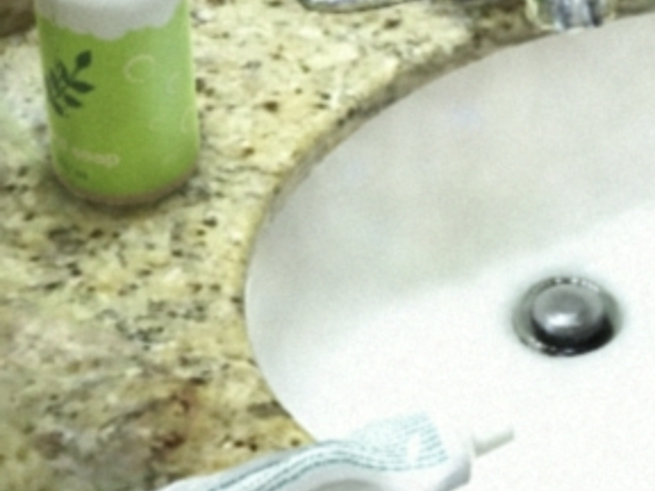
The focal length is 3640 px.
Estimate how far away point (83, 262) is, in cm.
159.7
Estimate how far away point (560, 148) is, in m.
1.808
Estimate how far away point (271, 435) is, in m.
1.514
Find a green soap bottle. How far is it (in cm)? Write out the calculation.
Pixel: (119, 94)
Endpoints: (41, 66), (193, 53)
Size in the image = sqrt((193 - 41)**2 + (66 - 53)**2) = 153 px
True size ~ 6.6 cm
Distance = focal length * true size / size in the image = 3640 * 6.6 / 153 = 157.0 cm
